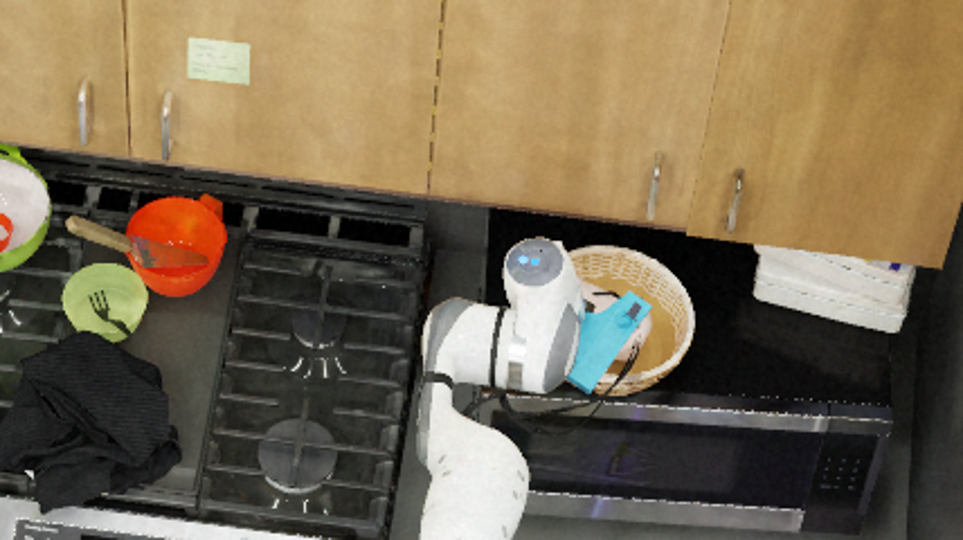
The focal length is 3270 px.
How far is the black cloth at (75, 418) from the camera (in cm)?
468.6
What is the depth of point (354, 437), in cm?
459.4
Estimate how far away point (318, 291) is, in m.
4.731
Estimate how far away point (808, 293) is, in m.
4.337
